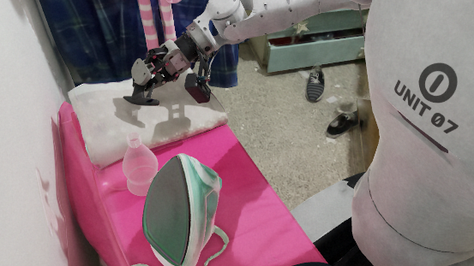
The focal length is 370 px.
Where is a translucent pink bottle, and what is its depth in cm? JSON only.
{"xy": [136, 164], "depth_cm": 68.0}
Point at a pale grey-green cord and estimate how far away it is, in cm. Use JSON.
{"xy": [226, 240], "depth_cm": 68.6}
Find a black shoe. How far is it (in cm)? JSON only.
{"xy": [345, 121], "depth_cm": 191.4}
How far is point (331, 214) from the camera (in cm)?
121.2
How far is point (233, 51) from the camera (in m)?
1.221
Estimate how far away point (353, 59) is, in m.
2.344
